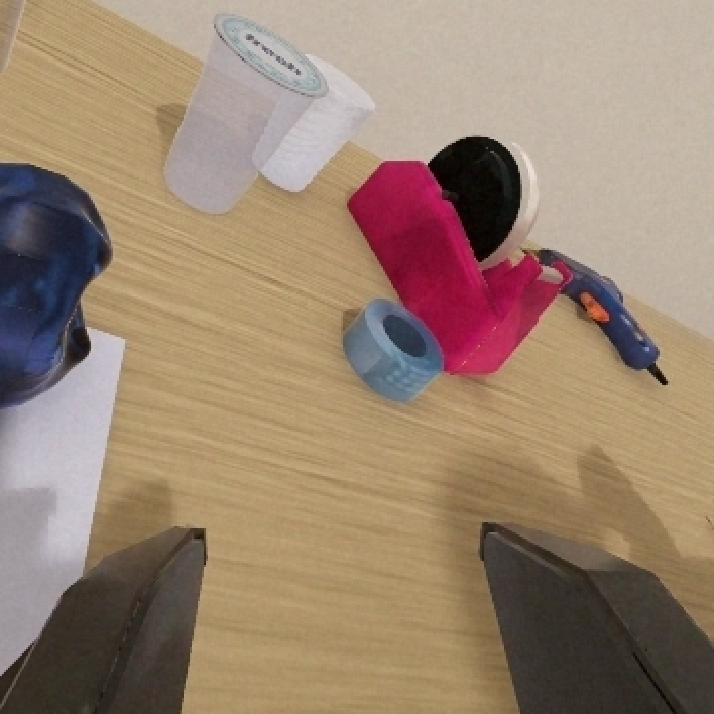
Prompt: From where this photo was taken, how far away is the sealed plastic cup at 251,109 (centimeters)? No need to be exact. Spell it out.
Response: Thirty-one centimetres

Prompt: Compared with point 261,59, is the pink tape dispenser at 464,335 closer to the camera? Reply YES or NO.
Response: NO

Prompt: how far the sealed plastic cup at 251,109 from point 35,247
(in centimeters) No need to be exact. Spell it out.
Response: Seventeen centimetres

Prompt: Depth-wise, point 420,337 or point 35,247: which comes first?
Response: Point 35,247

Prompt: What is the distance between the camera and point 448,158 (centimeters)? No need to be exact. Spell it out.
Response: Forty-three centimetres

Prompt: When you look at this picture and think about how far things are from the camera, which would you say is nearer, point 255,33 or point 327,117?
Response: Point 255,33

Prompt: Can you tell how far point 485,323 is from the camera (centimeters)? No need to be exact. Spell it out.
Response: Thirty-nine centimetres

